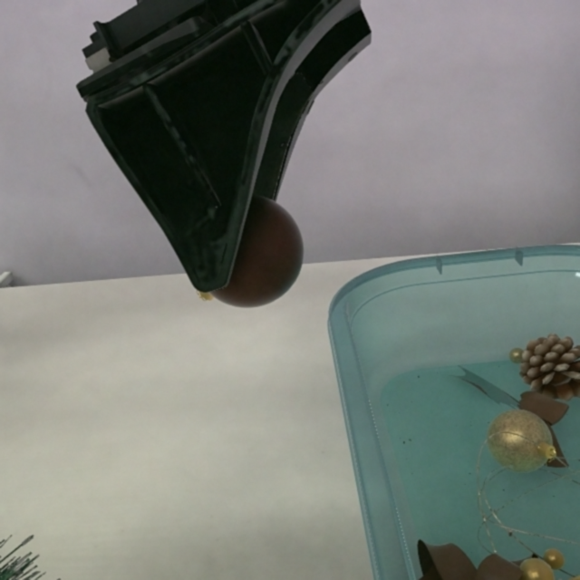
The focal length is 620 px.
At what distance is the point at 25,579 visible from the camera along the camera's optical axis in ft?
0.699

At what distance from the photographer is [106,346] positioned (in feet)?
1.925

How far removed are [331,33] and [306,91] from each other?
0.026 meters

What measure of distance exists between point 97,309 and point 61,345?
0.072m

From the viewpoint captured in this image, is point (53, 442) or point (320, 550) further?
point (53, 442)

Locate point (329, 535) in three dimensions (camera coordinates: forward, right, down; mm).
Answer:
(364, 23, 145)

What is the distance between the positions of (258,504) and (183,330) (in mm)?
246

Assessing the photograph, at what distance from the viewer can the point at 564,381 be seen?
44.2 cm

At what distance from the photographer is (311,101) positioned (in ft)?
0.923

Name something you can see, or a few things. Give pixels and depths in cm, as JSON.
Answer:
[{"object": "small gold glitter ball", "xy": [515, 420], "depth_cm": 37.7}]

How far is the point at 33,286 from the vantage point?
0.729m

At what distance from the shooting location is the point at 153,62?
21.0cm

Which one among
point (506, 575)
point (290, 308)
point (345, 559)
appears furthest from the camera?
point (290, 308)

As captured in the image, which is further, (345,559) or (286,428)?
(286,428)

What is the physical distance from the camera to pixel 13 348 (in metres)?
0.601

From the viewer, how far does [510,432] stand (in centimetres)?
36.9

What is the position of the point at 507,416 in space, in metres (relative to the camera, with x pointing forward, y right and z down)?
(0.383, 0.135, 0.078)

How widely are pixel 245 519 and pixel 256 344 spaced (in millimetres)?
205
